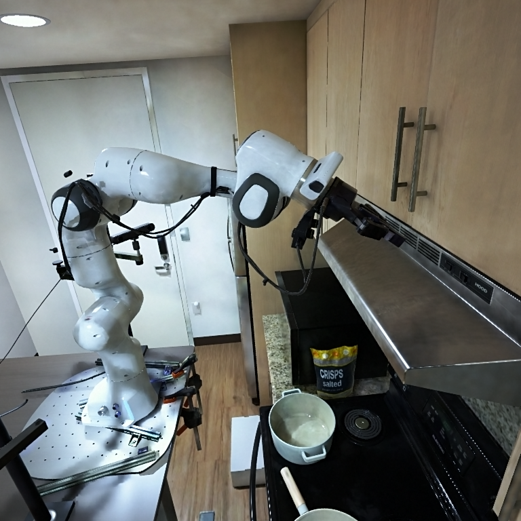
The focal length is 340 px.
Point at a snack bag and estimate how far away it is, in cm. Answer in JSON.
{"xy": [329, 382], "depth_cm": 149.4}
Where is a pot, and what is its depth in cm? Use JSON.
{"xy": [306, 442], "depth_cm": 127.9}
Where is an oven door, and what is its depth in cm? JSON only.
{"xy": [255, 454], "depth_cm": 133.7}
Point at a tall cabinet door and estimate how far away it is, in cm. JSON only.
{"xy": [315, 40], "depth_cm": 147.0}
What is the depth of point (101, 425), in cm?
99.7
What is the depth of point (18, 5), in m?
1.175
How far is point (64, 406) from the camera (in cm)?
111.8
